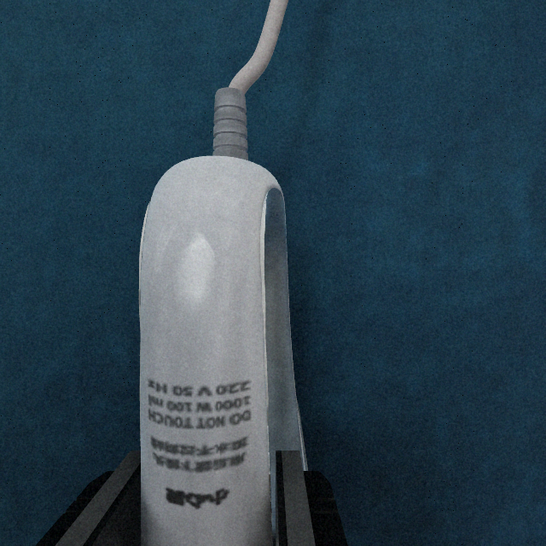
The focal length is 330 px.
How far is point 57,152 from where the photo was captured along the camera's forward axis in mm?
188

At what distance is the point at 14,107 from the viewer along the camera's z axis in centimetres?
18.8

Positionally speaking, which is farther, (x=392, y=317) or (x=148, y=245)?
(x=392, y=317)

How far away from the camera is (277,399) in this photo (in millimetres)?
123

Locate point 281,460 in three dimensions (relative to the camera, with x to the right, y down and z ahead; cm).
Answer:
(0.2, 4.9, 8.7)

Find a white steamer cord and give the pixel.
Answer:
(269, 40)

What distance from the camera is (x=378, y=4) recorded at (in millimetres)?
186

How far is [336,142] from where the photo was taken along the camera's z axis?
18.7 cm

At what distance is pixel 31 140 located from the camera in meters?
0.188

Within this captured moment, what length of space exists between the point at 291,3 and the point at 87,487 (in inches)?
9.28

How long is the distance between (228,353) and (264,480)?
3.2 centimetres

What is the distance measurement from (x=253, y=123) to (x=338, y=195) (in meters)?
0.063

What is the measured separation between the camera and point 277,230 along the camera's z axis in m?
0.110

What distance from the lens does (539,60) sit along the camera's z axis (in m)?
0.187

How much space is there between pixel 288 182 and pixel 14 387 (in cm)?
19.5

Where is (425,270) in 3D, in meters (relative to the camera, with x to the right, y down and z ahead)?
(0.086, -0.001, 0.188)

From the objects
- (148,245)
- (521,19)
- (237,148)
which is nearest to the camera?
(148,245)

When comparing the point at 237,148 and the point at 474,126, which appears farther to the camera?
the point at 474,126
